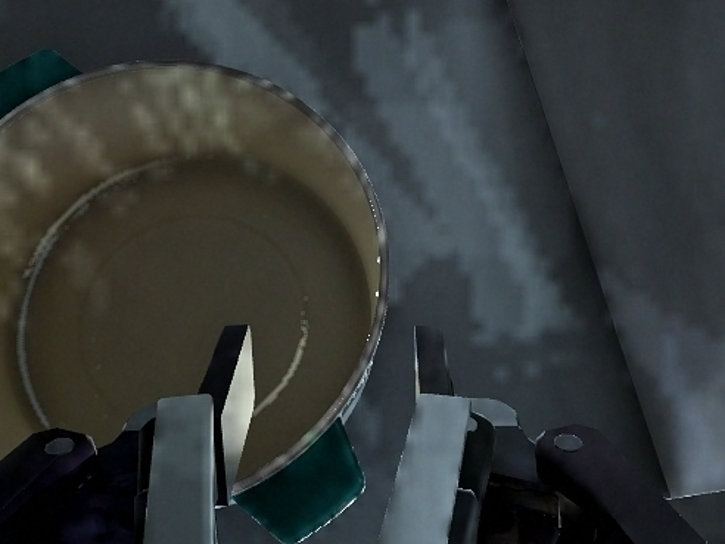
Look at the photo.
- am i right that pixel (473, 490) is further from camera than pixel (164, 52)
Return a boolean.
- false
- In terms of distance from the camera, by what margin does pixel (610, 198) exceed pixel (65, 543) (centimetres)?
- about 11.1 centimeters
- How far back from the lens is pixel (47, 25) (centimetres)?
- about 32.4 centimeters
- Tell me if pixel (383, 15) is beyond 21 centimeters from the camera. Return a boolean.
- true
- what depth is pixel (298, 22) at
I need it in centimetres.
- about 32.4 centimeters
